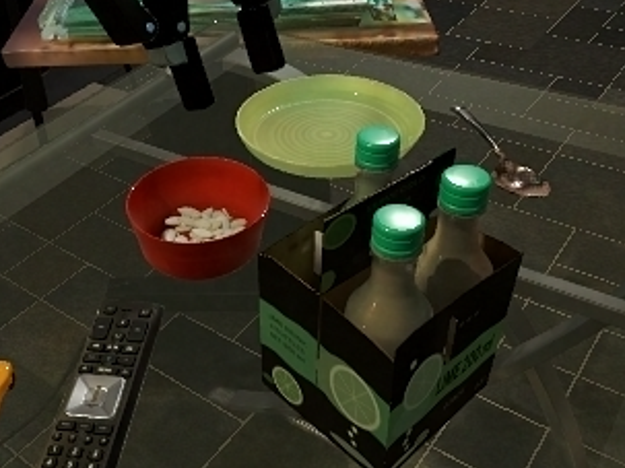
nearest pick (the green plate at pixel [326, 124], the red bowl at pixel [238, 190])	the red bowl
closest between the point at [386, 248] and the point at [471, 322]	the point at [386, 248]
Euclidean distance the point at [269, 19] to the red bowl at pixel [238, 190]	10.2 in
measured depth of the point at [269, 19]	16.0 in
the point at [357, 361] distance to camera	16.6 in
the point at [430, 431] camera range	18.9 in
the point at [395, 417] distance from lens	16.9 in
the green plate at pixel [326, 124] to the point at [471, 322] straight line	15.3 in
